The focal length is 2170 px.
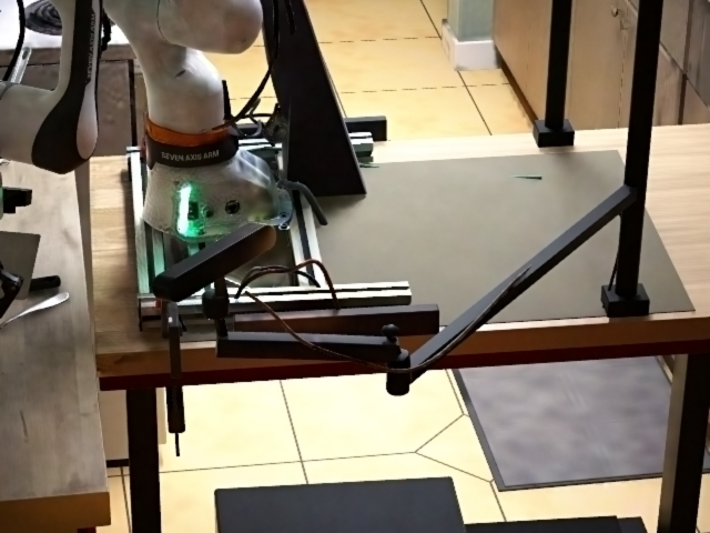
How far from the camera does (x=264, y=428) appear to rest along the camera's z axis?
4.502 m

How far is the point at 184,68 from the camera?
3120 mm

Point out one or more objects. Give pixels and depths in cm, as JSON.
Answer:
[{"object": "metal utensil", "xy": [54, 301], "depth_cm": 310.1}]

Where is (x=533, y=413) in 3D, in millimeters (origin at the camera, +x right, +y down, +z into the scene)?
(374, 308, 4546)

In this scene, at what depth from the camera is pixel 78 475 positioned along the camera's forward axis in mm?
2727

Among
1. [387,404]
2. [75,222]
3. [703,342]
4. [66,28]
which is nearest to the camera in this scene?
[66,28]

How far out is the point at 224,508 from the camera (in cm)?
385.7

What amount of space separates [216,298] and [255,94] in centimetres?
63.1

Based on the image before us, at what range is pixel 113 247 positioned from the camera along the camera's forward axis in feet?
10.676

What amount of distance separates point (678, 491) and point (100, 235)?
107.0 centimetres

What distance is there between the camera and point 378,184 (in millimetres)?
3421

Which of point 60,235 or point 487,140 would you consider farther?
point 487,140

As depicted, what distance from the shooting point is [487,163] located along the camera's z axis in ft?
11.425

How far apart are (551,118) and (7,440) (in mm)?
1157

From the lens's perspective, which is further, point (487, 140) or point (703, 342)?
point (487, 140)

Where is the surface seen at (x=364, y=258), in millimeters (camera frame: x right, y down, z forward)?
(14, -12, 3218)

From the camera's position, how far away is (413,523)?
3.825 m

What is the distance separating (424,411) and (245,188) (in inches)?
58.06
